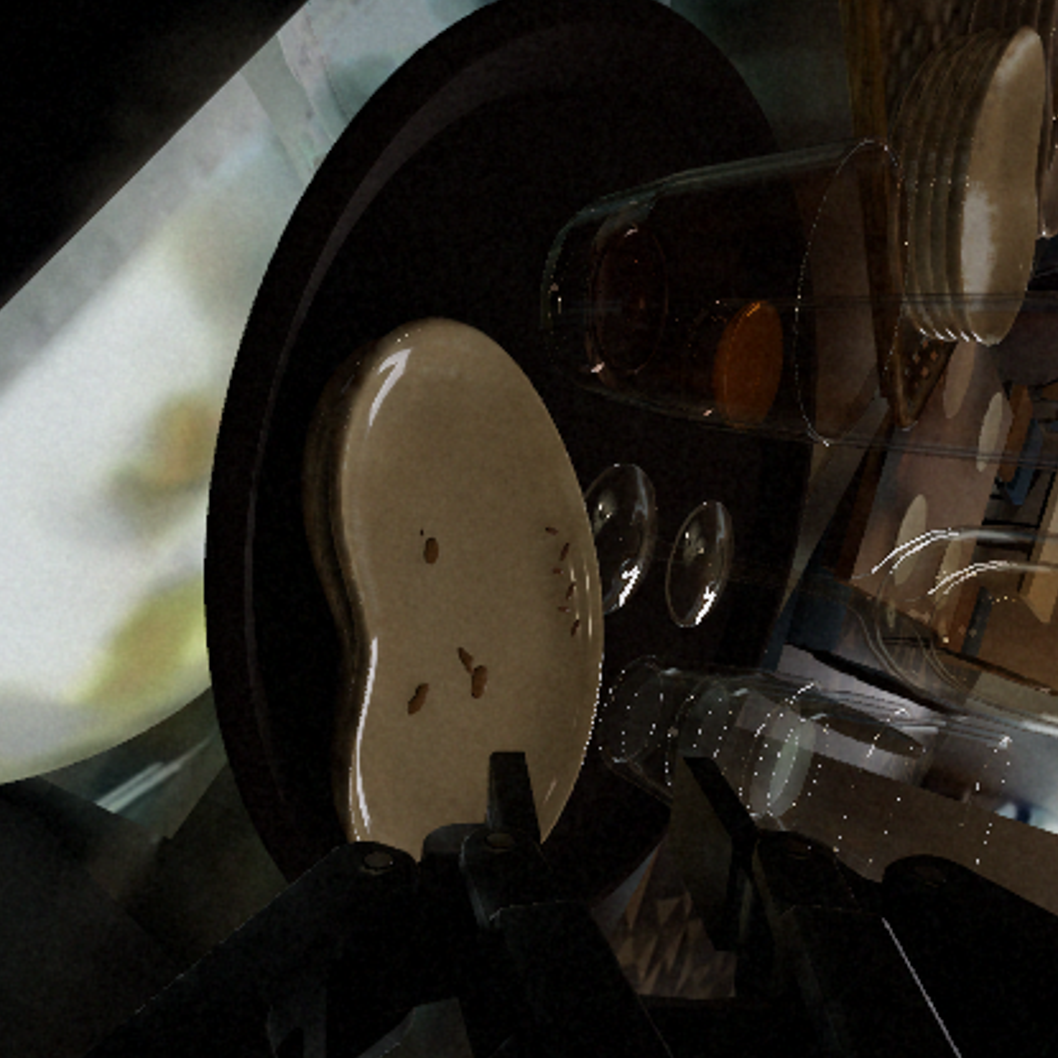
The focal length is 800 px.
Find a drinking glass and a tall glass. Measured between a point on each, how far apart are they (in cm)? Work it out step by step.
Drinking glass: pixel (628, 281), depth ≈ 24.1 cm
Tall glass: pixel (1054, 409), depth ≈ 26.2 cm
Offset across the image ≈ 14.6 cm
Depth offset = 26.2 - 24.1 = 2.1 cm
Distance = √(offset across the image² + depth offset²) = √(14.6² + 2.1²) = 14.8 cm
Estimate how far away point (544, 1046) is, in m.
0.077
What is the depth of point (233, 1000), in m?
0.085
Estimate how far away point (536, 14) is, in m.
0.219
